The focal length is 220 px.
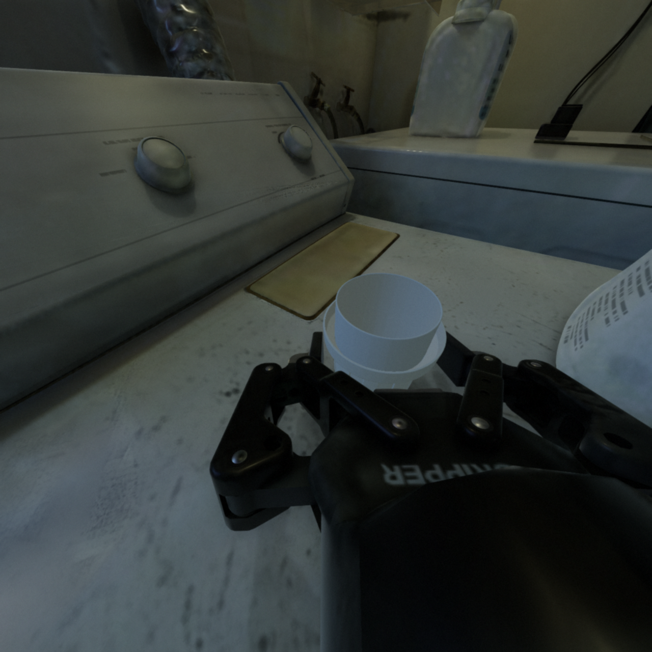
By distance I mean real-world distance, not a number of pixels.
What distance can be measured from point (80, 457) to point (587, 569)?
20.6 cm

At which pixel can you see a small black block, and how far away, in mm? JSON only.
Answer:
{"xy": [554, 128], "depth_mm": 492}

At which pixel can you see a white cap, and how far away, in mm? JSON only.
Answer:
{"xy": [382, 331], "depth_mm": 177}

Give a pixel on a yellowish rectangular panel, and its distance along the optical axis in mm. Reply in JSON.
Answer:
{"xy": [308, 276], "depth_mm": 253}

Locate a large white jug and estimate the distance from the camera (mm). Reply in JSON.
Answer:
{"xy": [442, 107], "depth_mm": 512}

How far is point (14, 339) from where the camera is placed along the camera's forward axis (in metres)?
0.130

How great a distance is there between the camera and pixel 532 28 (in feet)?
2.186

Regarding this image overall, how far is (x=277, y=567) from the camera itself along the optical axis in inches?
3.83

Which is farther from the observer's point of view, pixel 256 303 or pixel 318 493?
pixel 256 303

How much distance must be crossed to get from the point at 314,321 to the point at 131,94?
0.265m

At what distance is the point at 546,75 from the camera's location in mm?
698

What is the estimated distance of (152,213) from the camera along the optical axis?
0.182 metres

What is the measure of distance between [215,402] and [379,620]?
0.484 ft

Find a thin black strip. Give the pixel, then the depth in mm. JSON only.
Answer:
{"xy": [611, 145], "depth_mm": 409}

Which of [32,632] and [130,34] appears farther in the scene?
[130,34]

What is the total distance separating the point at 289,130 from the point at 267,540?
0.387 metres

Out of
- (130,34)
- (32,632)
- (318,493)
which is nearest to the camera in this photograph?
(318,493)

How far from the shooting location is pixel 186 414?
0.145 m

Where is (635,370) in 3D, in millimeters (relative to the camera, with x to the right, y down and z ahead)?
(157, 23, 111)

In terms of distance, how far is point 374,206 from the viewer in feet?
1.544

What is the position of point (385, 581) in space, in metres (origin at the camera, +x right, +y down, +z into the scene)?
(0.009, 0.038, 0.033)

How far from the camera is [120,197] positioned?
0.173 m
